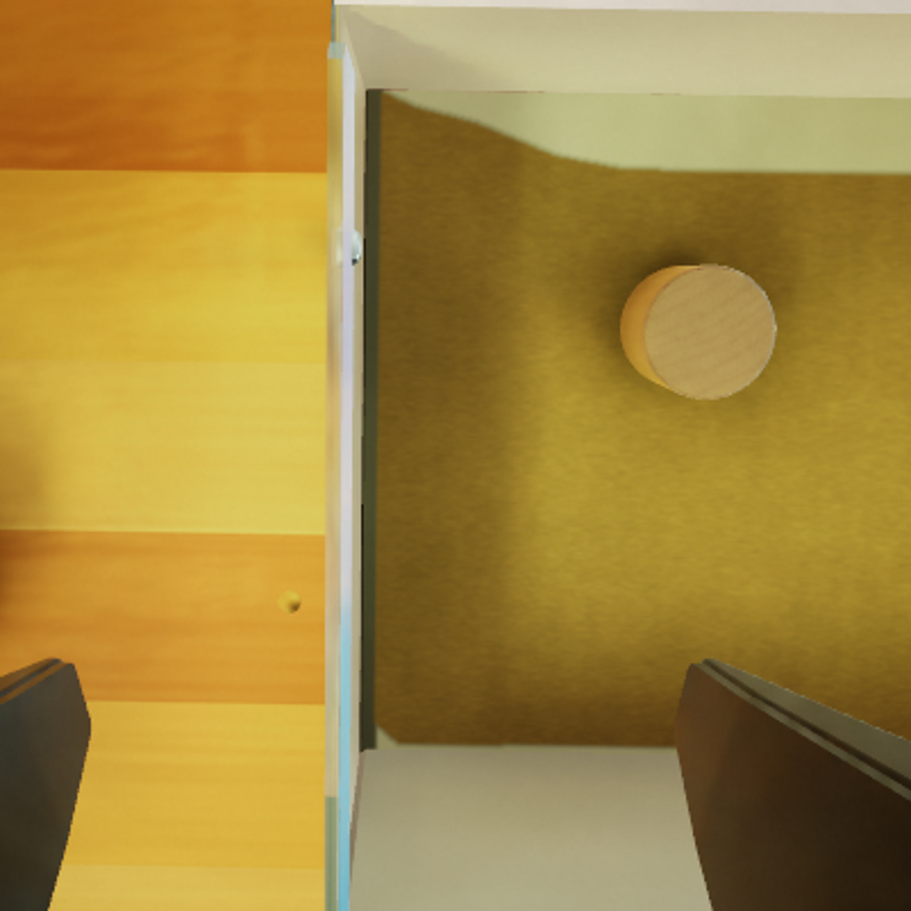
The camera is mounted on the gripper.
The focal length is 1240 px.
1. My fingers vs the small wooden cylinder: how far apart, left to right? (in inches) Reply in plain English.
The horizontal offset in the image from the tool tip to the small wooden cylinder is 2.8 inches to the right.
2. How much approach distance remains between the fingertips and the small wooden cylinder? (in inches) Reply in plain English.
The remaining forward travel before the fingers are even with the small wooden cylinder is 5.4 inches.
